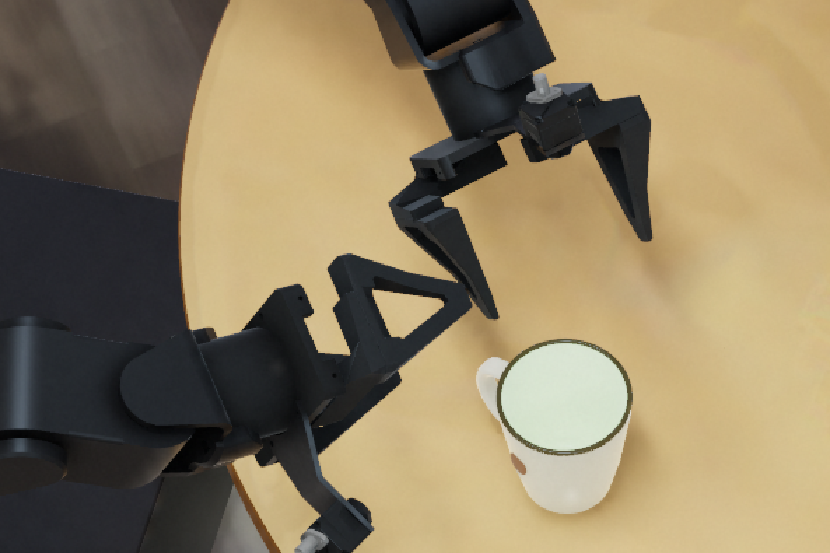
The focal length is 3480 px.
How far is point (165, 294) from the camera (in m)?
2.76
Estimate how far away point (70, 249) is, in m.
2.79
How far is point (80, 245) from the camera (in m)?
2.79
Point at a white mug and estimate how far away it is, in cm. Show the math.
Location: (559, 420)
Edge pixels: (535, 344), (605, 495)
Size in the image = √((605 - 535)² + (495 - 344)²) = 166 px
True size ≈ 10.1 cm
Distance from the camera = focal length × true size / size in the image = 3480 × 10.1 / 166 = 211.7 cm
